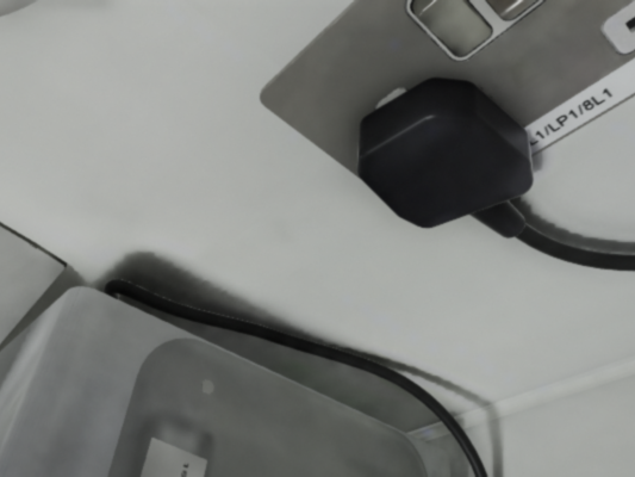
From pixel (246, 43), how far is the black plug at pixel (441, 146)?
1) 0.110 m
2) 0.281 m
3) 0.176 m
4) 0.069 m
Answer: 4)
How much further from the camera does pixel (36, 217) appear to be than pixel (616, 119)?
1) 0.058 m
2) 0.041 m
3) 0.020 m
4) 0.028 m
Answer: 1)
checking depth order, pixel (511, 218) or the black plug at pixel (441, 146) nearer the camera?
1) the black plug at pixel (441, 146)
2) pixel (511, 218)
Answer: 1)
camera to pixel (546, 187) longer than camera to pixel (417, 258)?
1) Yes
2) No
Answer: 2)
